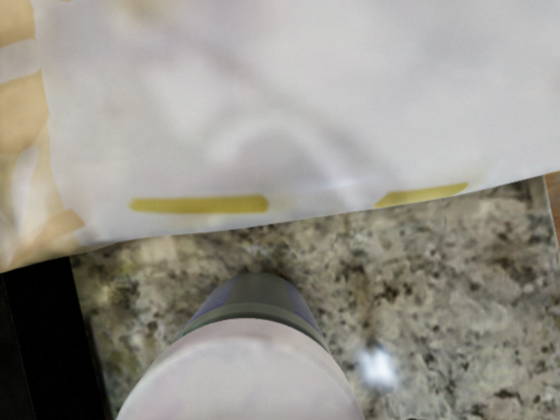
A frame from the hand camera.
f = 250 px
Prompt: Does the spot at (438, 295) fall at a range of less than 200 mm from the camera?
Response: Yes

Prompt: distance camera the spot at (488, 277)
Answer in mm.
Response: 147 mm

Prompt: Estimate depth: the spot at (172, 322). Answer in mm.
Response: 137 mm

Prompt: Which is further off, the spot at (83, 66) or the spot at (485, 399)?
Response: The spot at (485, 399)

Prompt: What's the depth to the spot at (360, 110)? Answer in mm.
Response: 88 mm

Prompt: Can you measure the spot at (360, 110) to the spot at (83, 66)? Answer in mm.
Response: 95 mm

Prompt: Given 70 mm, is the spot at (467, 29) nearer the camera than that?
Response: No

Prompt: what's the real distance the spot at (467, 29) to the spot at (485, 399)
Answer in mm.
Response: 190 mm

